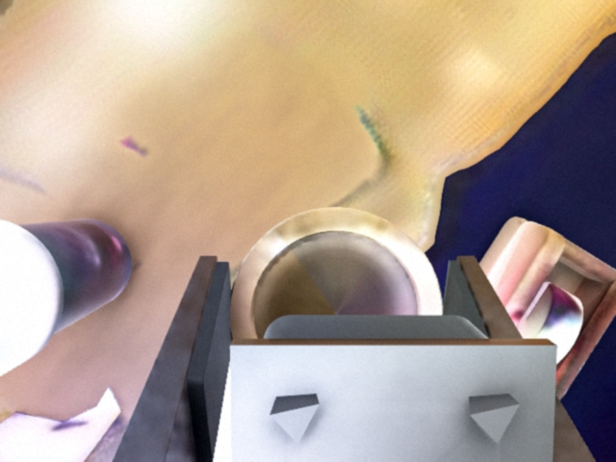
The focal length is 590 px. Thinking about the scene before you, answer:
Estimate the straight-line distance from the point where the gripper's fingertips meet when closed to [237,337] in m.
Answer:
0.026

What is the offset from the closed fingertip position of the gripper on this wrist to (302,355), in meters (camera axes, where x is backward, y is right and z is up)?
(0.100, -0.007, 0.007)

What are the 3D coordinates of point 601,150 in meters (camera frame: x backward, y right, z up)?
(-0.366, 0.181, 0.050)

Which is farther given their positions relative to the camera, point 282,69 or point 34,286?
point 282,69

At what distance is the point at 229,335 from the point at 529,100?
0.294 meters

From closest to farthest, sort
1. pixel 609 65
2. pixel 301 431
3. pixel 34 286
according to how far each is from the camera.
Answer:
pixel 301 431 < pixel 34 286 < pixel 609 65

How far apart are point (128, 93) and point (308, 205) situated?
0.131m

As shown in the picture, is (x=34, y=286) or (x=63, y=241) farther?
(x=63, y=241)

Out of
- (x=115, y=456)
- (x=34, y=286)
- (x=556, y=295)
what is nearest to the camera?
(x=115, y=456)

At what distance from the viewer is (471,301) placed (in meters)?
0.127

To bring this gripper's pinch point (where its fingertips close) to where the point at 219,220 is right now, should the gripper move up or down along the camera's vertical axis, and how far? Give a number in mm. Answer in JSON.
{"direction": "up", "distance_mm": 23}

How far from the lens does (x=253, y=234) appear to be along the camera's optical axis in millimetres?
375

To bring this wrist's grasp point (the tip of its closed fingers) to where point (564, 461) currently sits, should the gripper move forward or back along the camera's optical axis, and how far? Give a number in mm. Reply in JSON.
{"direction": "back", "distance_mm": 58}

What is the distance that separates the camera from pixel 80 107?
14.51 inches

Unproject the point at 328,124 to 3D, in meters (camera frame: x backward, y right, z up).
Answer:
(-0.370, 0.013, 0.066)

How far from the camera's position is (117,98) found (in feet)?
1.208

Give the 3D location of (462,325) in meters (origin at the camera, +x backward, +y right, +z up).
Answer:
(-0.061, 0.016, -0.010)

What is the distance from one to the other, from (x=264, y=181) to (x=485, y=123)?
14.3cm

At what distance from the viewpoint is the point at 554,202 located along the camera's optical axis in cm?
36.9

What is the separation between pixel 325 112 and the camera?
369 millimetres

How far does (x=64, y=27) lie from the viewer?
365 mm

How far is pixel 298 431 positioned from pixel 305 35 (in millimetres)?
346

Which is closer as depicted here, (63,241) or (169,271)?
(63,241)

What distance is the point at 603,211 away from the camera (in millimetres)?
369

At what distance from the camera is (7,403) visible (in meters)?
0.383

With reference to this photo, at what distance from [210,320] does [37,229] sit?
0.633ft

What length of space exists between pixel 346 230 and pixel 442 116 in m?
0.248
